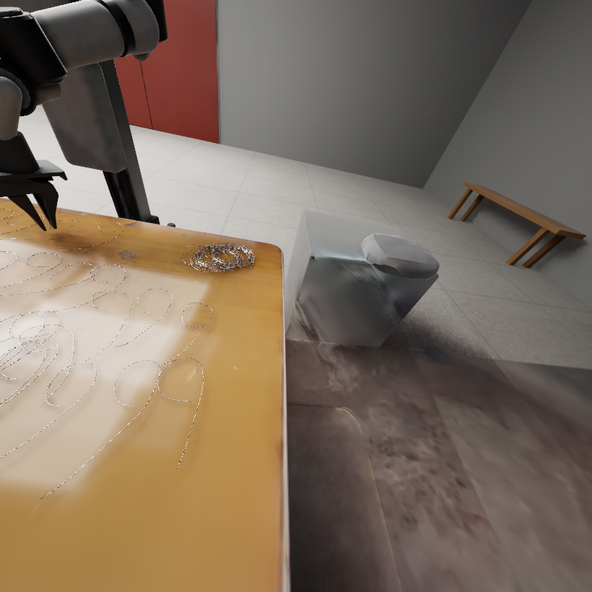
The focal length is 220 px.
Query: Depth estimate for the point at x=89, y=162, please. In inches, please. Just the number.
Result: 28.9
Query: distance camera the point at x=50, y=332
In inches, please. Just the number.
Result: 10.3
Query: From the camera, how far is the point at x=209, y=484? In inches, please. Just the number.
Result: 7.6
